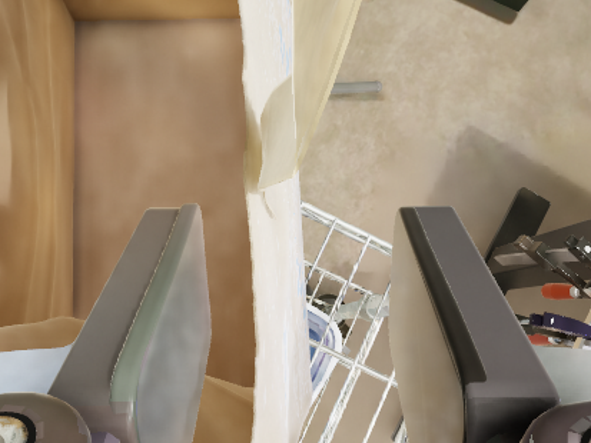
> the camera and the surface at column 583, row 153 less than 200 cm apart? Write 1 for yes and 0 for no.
1
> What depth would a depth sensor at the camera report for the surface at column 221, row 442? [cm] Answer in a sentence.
The estimated depth of the surface at column 221, row 442 from the camera is 19 cm.
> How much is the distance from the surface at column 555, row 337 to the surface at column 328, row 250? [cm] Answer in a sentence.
Going straight from the surface at column 555, row 337 to the surface at column 328, row 250 covers 74 cm.
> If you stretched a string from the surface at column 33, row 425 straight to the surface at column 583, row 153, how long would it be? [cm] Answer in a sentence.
In the real scene, the surface at column 33, row 425 and the surface at column 583, row 153 are separated by 170 cm, point to point.
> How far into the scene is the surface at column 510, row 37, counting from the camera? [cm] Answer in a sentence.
From the viewpoint of this photo, the surface at column 510, row 37 is 159 cm away.
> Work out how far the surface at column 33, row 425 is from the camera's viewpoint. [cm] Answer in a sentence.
In this image, the depth of the surface at column 33, row 425 is roughly 4 cm.
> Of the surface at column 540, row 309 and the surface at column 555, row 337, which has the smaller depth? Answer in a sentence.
Comparing how far the surface at column 540, row 309 and the surface at column 555, row 337 are from the camera, the nearer is the surface at column 555, row 337.
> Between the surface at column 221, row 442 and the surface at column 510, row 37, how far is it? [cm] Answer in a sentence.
The distance from the surface at column 510, row 37 to the surface at column 221, row 442 is 162 cm.
